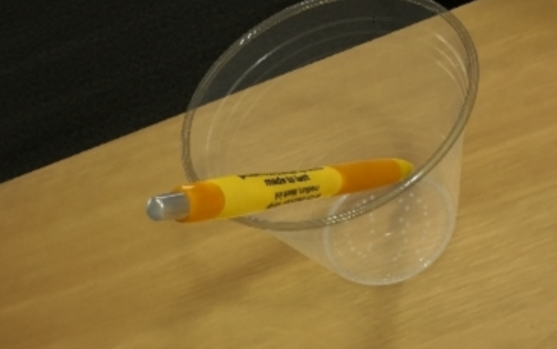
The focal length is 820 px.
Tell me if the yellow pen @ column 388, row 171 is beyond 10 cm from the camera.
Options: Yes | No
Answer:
Yes
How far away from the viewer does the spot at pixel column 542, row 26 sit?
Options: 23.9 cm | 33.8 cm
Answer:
33.8 cm
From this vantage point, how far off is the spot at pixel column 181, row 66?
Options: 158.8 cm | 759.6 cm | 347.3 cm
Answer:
158.8 cm
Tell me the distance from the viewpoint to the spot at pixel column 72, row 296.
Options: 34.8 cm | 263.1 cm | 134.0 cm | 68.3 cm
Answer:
34.8 cm
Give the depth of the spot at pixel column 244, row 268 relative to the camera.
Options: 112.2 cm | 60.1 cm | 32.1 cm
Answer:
32.1 cm
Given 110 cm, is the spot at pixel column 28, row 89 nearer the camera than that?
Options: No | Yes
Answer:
No
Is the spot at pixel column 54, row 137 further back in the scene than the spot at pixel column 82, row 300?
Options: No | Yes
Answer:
Yes
